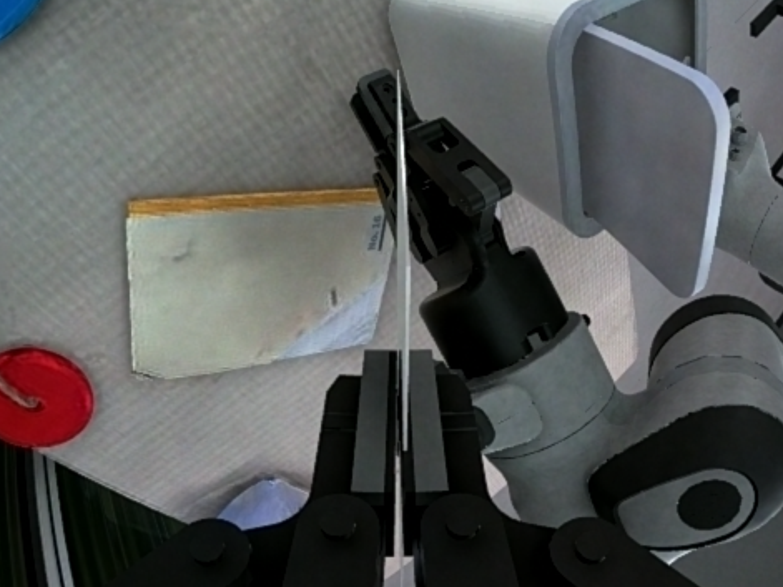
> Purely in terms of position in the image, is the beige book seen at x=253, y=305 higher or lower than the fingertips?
Higher
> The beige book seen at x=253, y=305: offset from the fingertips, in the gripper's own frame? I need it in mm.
Left: 107 mm; down: 152 mm; forward: 246 mm
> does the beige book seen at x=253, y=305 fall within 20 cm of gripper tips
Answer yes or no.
No
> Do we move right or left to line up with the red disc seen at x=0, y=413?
Left
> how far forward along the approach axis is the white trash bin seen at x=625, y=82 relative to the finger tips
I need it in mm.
138 mm
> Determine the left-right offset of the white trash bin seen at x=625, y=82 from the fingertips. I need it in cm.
Right: 9.9 cm
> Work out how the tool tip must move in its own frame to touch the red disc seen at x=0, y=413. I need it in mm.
Left: 294 mm; down: 181 mm; forward: 133 mm
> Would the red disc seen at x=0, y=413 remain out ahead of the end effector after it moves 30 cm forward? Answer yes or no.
No
